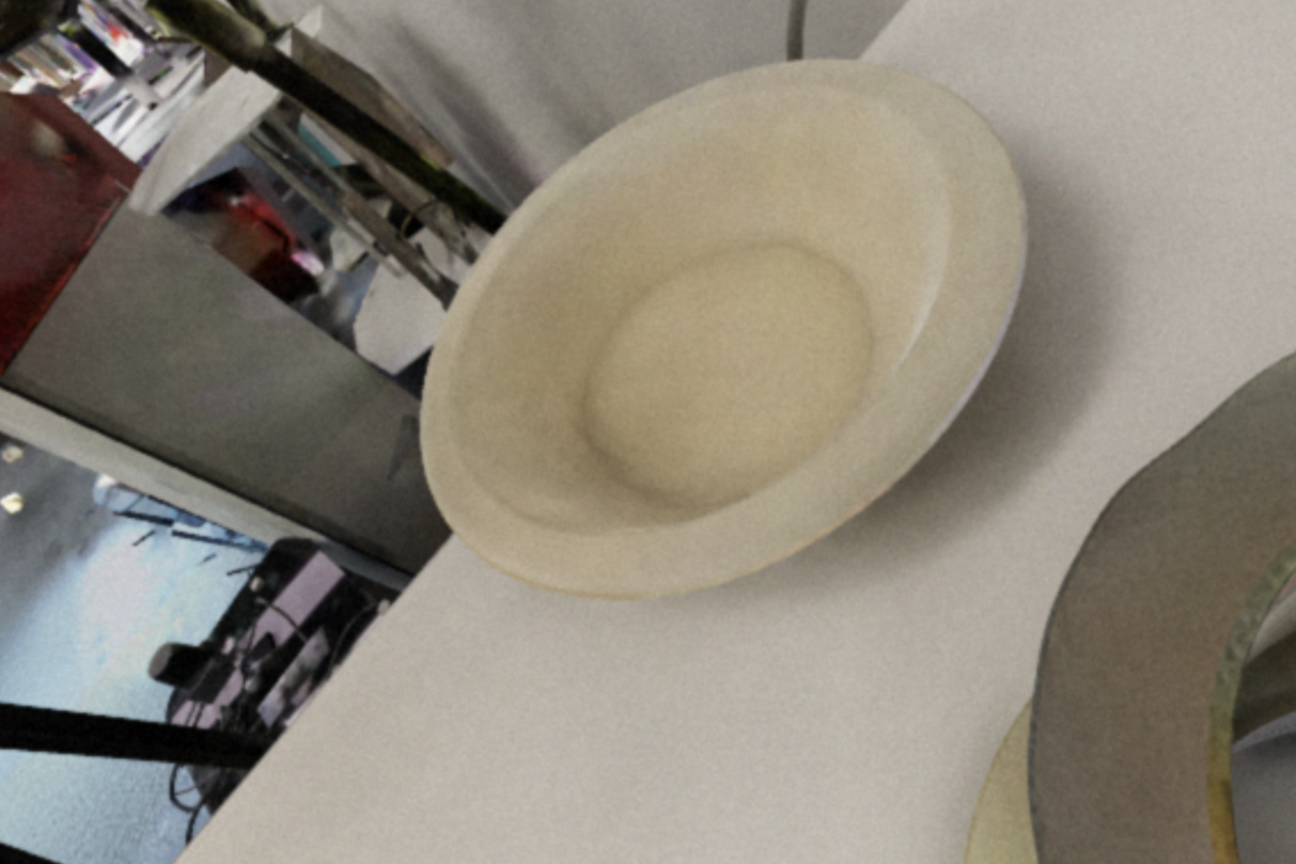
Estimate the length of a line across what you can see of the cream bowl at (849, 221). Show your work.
Real size ≈ 14.8 cm
Edges: (443, 516), (1004, 142)
Size in the image = √((1004 − 443)² + (516 − 142)²) = 674 px
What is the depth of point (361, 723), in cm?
19.8
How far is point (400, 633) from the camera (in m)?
0.208
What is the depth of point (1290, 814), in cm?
9.8
